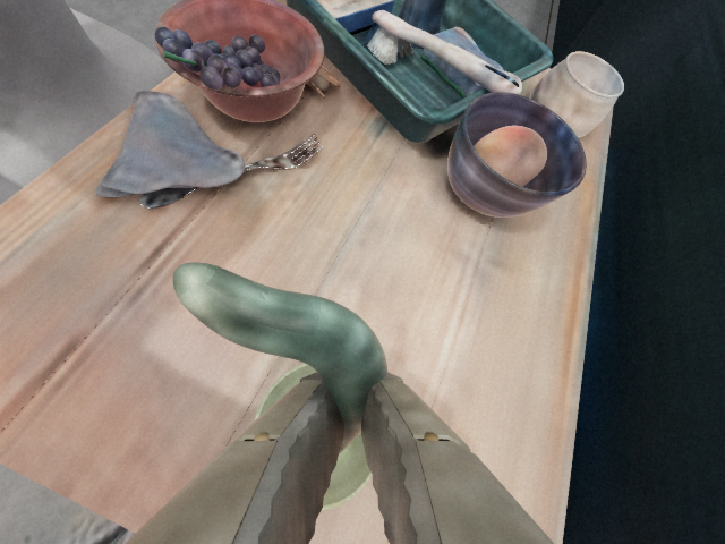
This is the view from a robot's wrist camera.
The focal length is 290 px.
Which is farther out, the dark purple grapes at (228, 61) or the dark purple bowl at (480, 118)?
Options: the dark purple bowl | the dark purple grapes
the dark purple bowl
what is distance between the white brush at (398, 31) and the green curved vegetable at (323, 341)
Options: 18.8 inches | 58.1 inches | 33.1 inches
18.8 inches
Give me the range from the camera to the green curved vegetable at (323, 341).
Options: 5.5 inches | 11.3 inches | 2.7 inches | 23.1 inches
2.7 inches
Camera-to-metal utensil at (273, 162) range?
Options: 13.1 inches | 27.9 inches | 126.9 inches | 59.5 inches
13.1 inches
